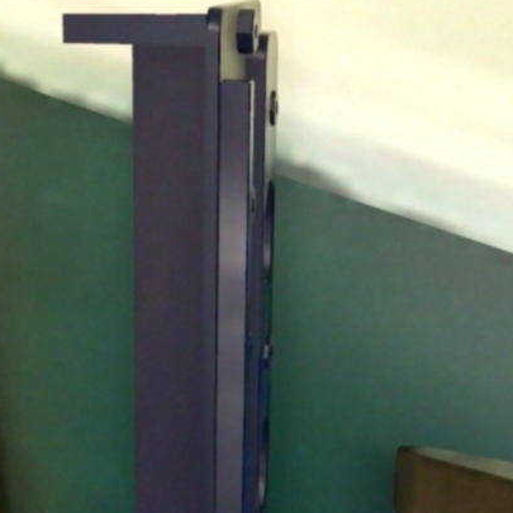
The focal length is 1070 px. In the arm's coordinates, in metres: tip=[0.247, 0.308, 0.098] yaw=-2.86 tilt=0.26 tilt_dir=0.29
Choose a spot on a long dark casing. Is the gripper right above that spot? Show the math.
Long dark casing: pixel (217, 110)
Where the gripper would land: (224, 325)
Gap right in the image ≈ 0.006 m
Gap up in the image ≈ 0.053 m
Image right, in the arm's axes = (cos(yaw), sin(yaw)) = (cos(-2.86), sin(-2.86)) = (-0.961, -0.278)
Image up, in the arm's axes = (-sin(yaw), cos(yaw)) = (0.278, -0.961)
Move = gap right × image right + gap up × image up = 0.006 × (-0.961, -0.278) + 0.053 × (0.278, -0.961) = (0.009, -0.053) m
Target = tip + move = (0.247, 0.308) + (0.009, -0.053) = (0.256, 0.255) m
Distance to move = √(0.009² + (-0.053)²) = 0.054 m
Lined up (within 0.02 m)? 0.054 ≥ 0.02, so no
